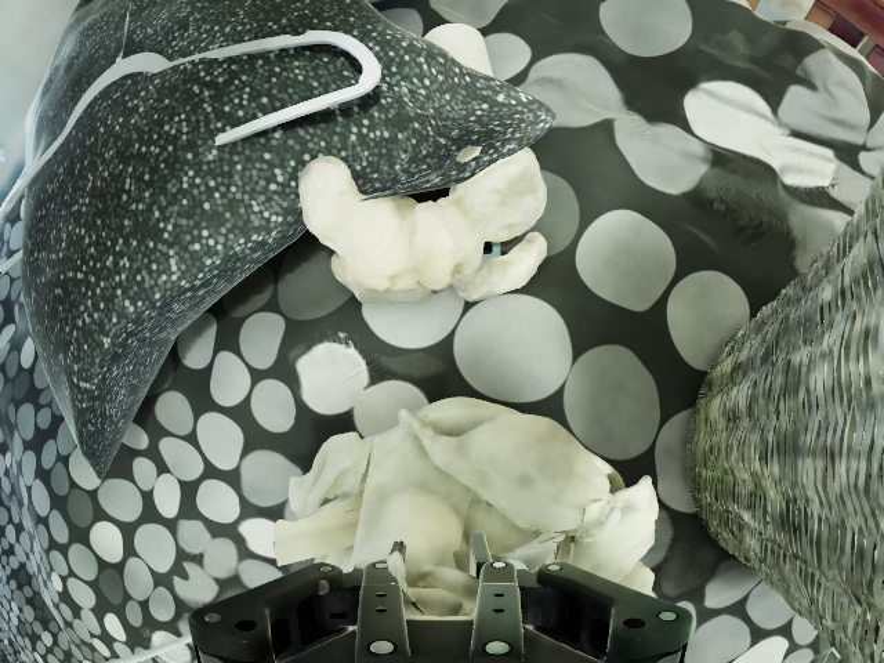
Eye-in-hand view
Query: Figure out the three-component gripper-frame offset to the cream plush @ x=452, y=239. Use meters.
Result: Right by 0.006 m / up by 0.161 m / forward by 0.051 m
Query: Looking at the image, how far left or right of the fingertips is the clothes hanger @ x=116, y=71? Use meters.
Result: Left by 0.275 m
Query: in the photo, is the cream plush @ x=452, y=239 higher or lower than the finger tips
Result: Higher
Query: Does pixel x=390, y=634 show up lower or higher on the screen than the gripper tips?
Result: Lower
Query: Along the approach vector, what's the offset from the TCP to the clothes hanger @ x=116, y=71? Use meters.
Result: 0.023 m
